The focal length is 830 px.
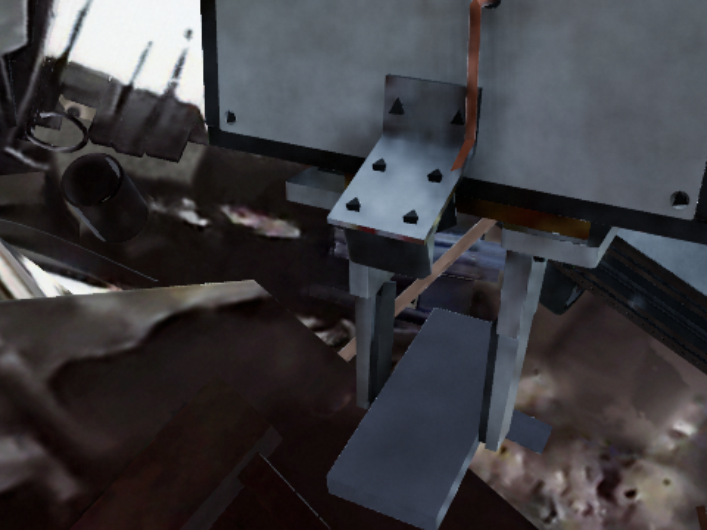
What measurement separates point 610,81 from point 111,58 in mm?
1144

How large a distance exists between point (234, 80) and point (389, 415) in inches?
4.80

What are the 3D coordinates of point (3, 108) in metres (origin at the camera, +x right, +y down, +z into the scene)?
(-0.457, -0.205, 1.089)

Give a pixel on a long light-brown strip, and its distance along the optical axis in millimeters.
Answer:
(399, 304), 583 millimeters

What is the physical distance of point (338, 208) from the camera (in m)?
0.215

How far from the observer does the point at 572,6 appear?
199 millimetres

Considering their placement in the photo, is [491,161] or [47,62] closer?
[491,161]

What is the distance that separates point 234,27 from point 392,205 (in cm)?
7.8

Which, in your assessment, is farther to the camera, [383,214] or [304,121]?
[304,121]

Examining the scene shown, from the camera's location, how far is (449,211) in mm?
225

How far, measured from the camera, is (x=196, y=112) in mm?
1198

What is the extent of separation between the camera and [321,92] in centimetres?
23.9

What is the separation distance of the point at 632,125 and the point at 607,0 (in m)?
0.030

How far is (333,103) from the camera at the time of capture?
0.239 m

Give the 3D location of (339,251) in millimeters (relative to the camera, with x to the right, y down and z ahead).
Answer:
(-20, -20, 1171)

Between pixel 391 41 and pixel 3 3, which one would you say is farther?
pixel 3 3

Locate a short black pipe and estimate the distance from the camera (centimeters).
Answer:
(87, 202), 121.8 centimeters

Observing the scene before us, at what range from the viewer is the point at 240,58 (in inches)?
9.76

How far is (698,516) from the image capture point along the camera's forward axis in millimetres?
1001
